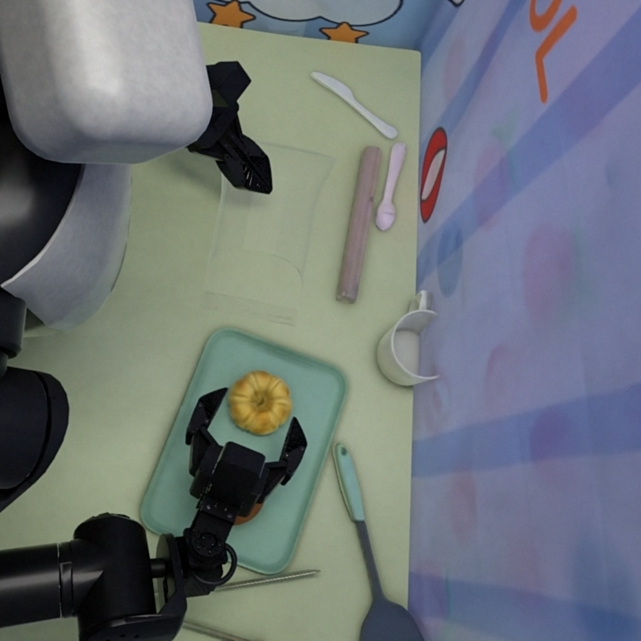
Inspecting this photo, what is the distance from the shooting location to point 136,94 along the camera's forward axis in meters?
0.402

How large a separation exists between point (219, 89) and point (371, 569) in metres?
0.673

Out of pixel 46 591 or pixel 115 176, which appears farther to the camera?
pixel 46 591

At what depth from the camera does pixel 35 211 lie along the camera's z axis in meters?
0.492

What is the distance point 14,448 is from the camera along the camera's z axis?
1.661ft

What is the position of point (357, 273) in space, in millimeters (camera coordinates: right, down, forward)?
(56, -71, 1140)

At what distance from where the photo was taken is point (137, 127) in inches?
16.26

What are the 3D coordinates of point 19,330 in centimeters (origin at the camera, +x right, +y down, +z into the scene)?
(-20.9, 0.7, 52.4)

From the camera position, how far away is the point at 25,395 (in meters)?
0.518

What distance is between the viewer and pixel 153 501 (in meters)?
1.047

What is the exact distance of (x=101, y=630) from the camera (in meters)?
0.713

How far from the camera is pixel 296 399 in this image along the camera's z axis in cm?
110.9

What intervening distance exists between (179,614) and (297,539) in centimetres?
33.3

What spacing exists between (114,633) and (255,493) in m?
0.220

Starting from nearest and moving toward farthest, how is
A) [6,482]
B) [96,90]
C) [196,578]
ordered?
1. [96,90]
2. [6,482]
3. [196,578]

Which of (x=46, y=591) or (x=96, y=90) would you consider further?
(x=46, y=591)

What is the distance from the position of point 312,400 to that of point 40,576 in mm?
480
